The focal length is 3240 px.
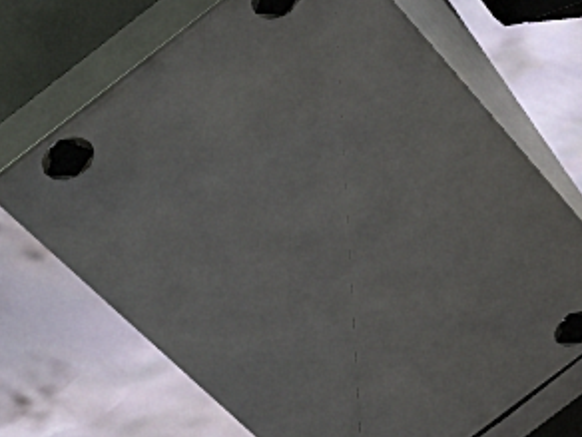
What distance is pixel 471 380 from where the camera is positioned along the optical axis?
0.37 metres

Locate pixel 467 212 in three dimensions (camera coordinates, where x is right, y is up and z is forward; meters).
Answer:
(0.019, 0.001, 0.353)

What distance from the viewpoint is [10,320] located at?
57.5cm

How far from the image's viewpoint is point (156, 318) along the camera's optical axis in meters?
0.35

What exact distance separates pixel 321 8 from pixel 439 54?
0.054ft

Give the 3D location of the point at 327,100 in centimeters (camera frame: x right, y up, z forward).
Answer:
(0.4, 1.2, 33.5)

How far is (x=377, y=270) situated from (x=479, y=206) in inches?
0.51

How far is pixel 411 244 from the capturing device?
0.35m

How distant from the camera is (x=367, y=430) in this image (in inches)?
14.54

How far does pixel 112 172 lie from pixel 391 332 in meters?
0.04

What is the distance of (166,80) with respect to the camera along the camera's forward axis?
0.33m

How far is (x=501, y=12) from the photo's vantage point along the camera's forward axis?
1.392ft

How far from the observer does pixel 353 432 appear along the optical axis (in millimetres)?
369

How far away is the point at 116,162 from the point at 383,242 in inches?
1.41

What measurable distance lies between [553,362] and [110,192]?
2.63 inches

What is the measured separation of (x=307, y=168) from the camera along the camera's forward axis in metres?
0.34

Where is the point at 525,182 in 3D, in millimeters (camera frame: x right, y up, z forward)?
(26, 4, 353)
